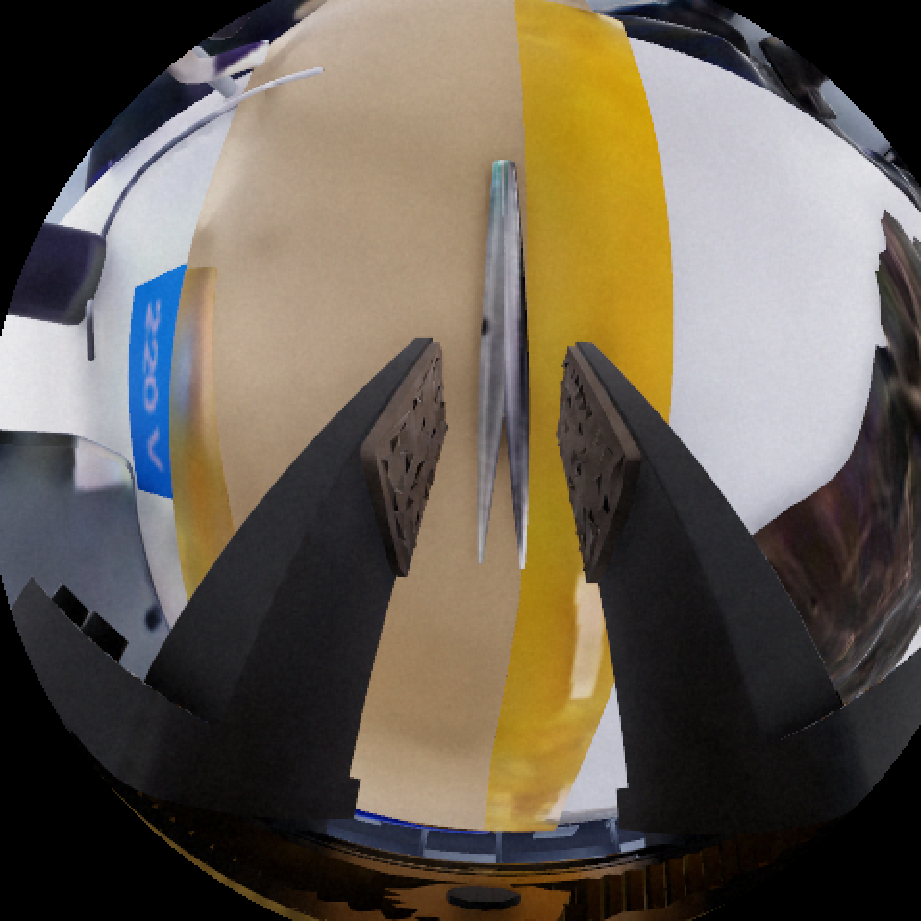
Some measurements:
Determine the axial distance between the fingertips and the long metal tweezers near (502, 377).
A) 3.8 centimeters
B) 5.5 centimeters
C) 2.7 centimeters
C
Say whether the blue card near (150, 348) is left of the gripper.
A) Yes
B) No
A
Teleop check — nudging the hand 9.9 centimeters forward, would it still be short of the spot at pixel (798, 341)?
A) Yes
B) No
B
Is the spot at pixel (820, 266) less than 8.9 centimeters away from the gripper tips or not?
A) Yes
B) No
B
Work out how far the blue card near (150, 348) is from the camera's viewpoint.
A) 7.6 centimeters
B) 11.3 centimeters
B
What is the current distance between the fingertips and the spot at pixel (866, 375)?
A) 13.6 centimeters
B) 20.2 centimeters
B
